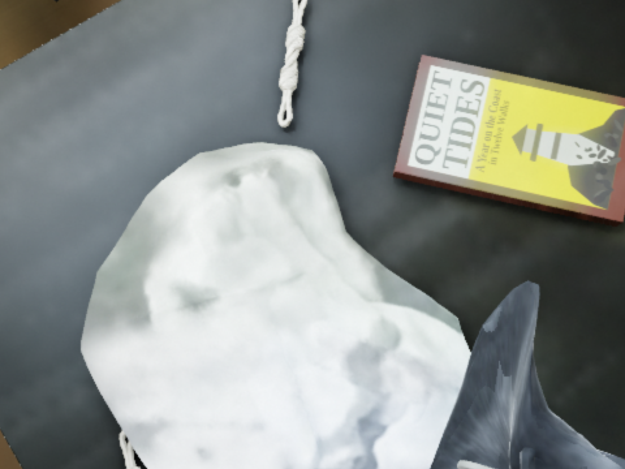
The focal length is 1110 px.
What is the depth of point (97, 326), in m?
0.865
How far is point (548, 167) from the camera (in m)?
0.915
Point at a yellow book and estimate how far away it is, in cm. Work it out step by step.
Location: (514, 116)
Endpoints: (507, 203), (533, 78)
Size in pixels = sqrt((533 - 507)**2 + (203 - 78)**2) = 128 px
True size ~ 10.8 cm
Distance from the camera = focal length * true size / size in pixels = 1110 * 10.8 / 128 = 93.7 cm
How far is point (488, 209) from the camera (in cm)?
93.1
